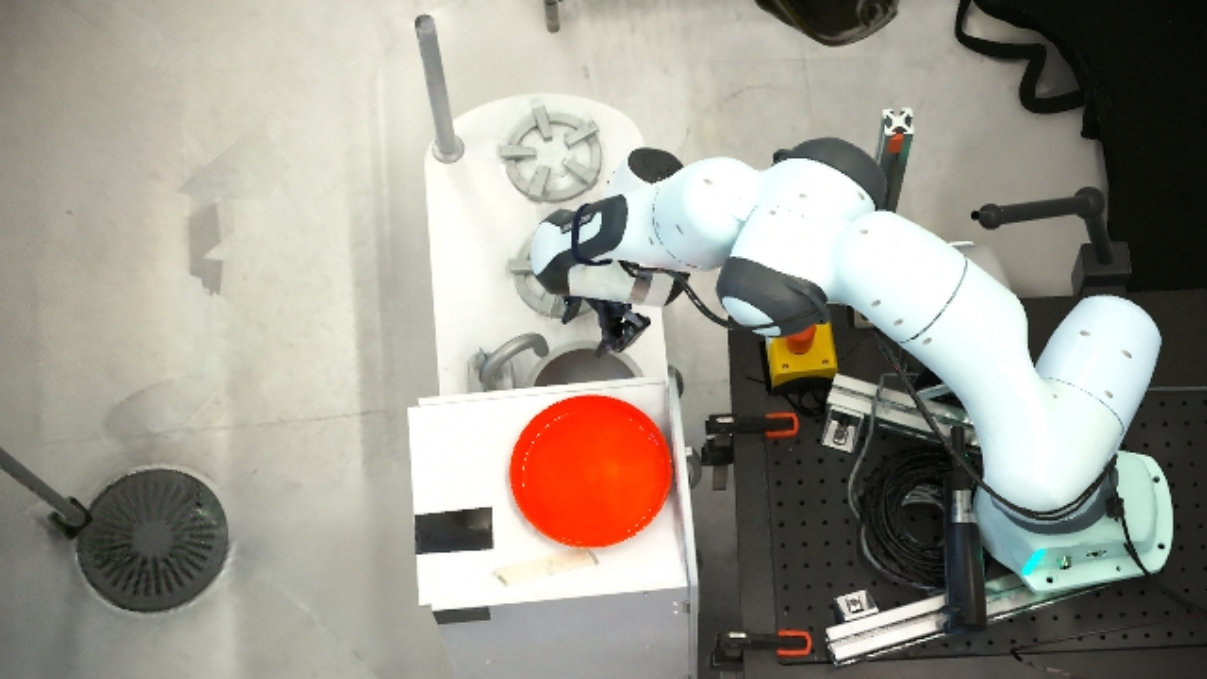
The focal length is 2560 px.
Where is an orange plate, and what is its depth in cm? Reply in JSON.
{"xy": [557, 480], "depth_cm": 289.3}
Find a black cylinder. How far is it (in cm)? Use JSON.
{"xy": [957, 525], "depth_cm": 288.8}
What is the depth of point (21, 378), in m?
3.857
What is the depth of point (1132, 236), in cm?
380.7
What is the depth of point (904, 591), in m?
2.934
